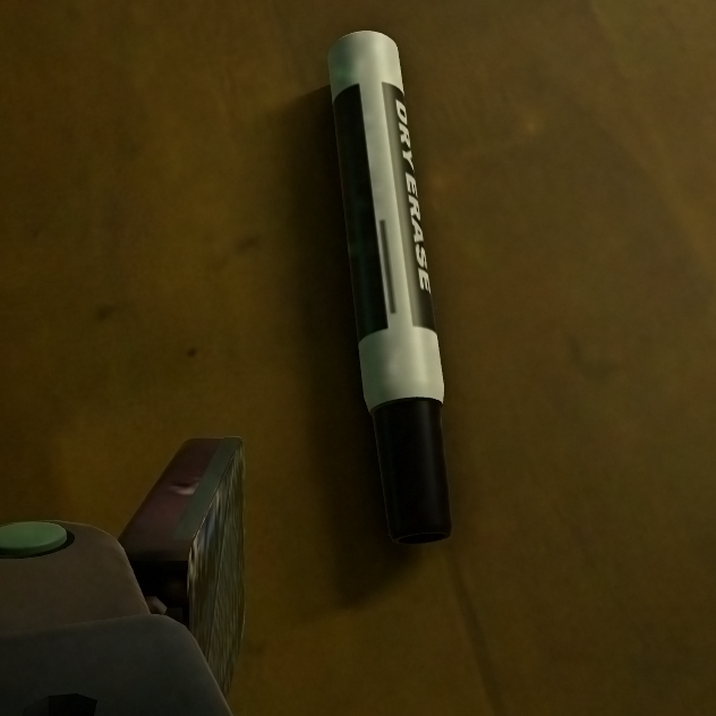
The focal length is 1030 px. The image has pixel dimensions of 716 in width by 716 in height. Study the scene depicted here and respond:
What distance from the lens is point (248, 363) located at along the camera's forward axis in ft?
0.759

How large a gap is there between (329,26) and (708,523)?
15.3 cm

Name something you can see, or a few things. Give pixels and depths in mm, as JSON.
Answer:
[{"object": "marker pen", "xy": [378, 261], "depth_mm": 221}]

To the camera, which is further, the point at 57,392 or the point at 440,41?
the point at 440,41

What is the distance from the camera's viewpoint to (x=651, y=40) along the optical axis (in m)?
0.264

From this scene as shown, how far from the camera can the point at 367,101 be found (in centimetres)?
23.5

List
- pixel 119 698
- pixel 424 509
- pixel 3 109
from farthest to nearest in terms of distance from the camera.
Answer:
1. pixel 3 109
2. pixel 424 509
3. pixel 119 698

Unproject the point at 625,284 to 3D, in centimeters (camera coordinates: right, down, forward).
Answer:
(6.2, -1.7, 23.9)

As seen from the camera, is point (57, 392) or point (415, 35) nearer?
point (57, 392)

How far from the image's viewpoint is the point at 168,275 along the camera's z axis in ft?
0.783

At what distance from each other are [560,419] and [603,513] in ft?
0.073

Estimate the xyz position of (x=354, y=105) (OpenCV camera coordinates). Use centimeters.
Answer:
(-0.1, -5.8, 23.6)

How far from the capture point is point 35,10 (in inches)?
10.43

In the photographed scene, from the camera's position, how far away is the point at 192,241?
9.52 inches

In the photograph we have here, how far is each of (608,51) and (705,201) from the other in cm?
4.8

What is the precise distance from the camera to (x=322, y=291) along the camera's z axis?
0.238 meters

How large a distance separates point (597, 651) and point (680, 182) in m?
0.113

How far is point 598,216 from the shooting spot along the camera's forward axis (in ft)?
0.804
